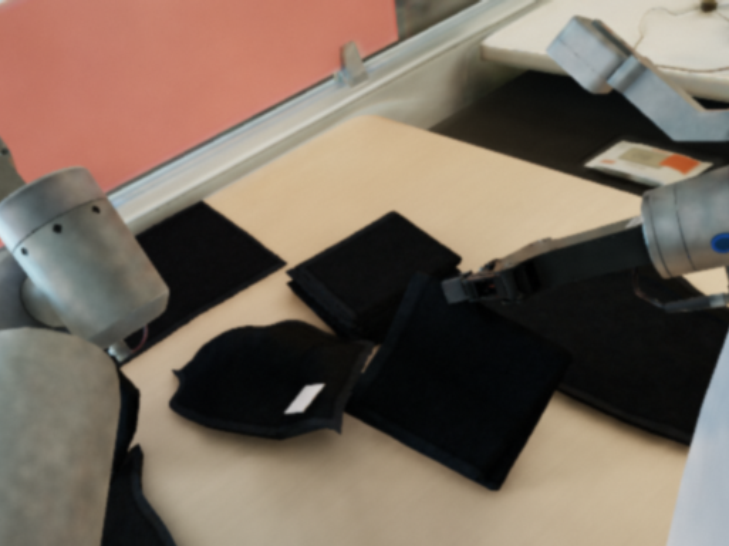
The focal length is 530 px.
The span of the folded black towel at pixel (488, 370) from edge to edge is 6 inches.
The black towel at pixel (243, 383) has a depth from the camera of 23 inches.
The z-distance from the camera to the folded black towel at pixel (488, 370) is 18 inches.
